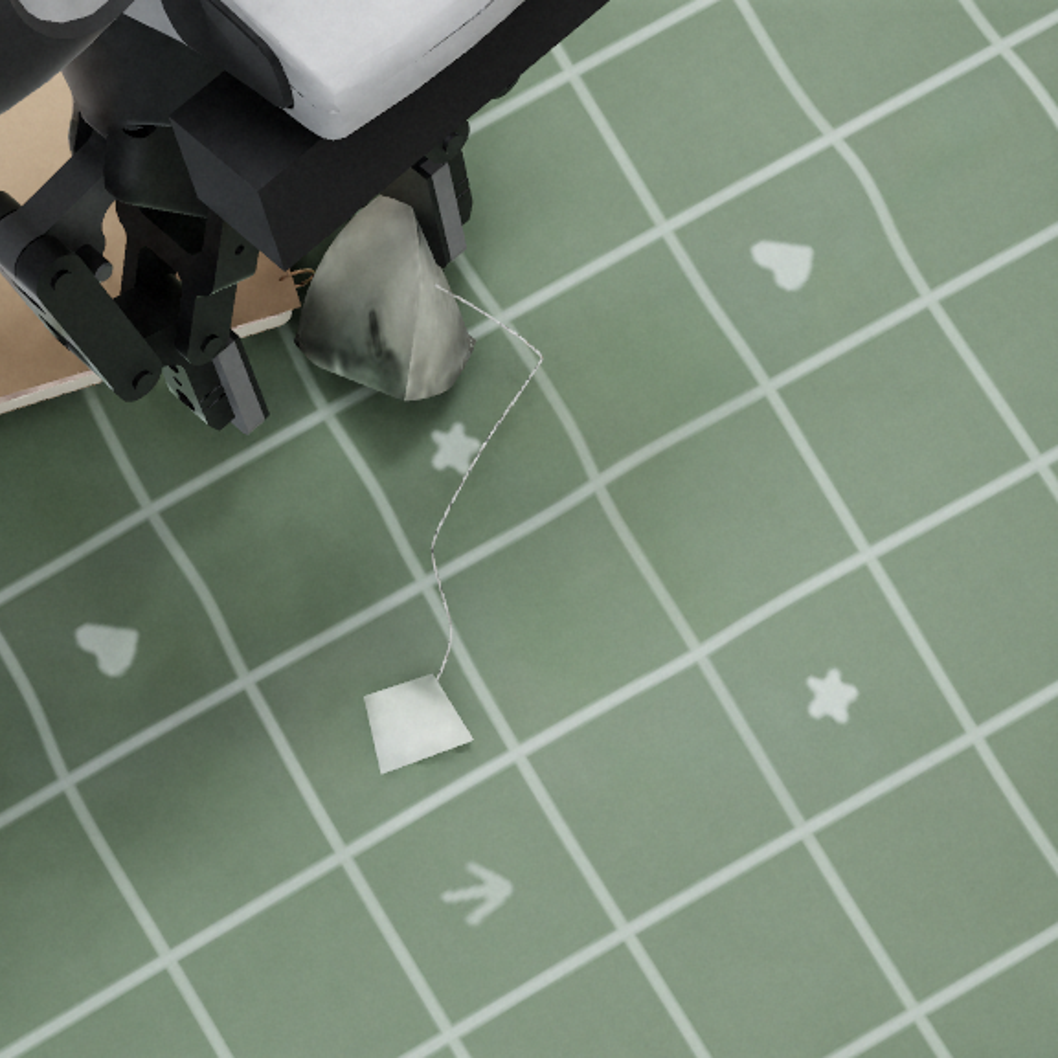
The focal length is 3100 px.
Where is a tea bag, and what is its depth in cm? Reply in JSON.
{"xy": [377, 316], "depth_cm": 72.9}
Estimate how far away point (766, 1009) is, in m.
0.71
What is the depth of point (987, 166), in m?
0.76
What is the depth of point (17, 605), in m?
0.74
